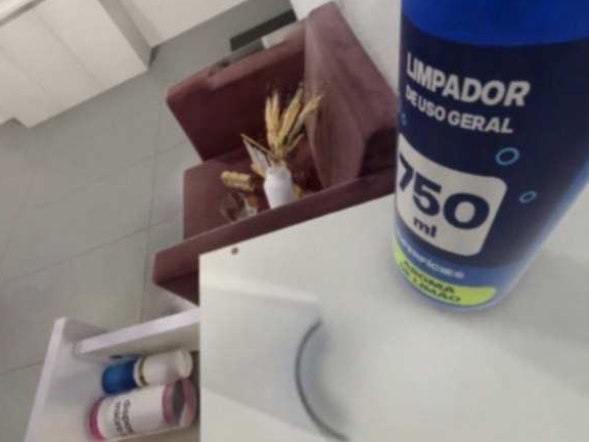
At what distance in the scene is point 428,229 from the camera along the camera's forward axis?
0.14 m

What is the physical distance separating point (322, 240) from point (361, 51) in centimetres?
59.7

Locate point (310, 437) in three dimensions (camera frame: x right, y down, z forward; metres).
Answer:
(0.008, 0.130, 0.175)

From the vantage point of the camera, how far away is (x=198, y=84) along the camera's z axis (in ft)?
3.44

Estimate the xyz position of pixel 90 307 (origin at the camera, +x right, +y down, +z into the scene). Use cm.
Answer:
(-112.8, 47.5, 154.8)

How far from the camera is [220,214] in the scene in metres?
1.02

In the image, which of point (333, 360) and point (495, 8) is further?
point (333, 360)

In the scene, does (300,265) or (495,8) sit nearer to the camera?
(495,8)

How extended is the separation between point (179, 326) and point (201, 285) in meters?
0.07

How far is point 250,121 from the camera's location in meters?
1.14

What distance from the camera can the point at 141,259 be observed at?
5.357 ft

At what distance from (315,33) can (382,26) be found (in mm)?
291

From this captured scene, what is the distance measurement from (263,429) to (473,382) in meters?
0.13

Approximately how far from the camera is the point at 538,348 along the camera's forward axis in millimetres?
174

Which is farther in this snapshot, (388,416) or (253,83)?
(253,83)

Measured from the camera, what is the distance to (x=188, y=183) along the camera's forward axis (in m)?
1.15

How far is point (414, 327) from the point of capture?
0.19 m
